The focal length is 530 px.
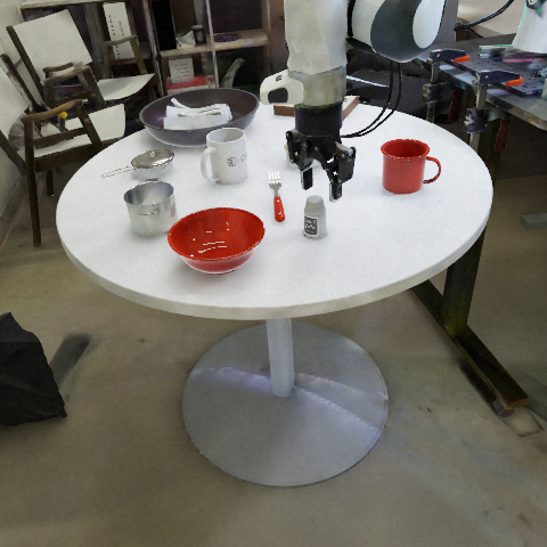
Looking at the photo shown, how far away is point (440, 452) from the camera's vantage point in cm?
143.8

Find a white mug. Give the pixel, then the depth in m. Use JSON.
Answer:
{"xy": [235, 165], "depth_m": 1.106}

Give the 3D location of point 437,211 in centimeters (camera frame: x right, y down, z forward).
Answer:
(30.0, -11.5, 99.8)

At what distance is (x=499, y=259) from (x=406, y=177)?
122.7cm

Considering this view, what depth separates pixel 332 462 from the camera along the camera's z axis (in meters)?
1.409

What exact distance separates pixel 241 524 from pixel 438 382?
2.318 feet

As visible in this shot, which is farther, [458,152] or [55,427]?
[55,427]

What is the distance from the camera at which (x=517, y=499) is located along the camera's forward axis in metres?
1.330

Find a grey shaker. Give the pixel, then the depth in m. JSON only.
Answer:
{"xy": [316, 203], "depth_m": 0.909}

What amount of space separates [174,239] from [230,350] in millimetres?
905

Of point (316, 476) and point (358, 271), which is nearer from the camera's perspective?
point (358, 271)

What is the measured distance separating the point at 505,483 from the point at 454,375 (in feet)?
1.150

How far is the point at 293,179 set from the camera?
1.135 meters

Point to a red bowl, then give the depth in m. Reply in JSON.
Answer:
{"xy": [193, 239], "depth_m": 0.933}

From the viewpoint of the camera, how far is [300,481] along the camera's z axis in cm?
137.2

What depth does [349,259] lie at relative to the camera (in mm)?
894

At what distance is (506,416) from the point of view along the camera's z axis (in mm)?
1512

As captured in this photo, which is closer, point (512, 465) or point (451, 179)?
point (451, 179)

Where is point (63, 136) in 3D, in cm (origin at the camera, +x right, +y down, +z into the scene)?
(-84.2, -55.0, 208.6)

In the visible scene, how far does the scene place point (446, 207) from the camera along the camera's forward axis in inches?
39.58
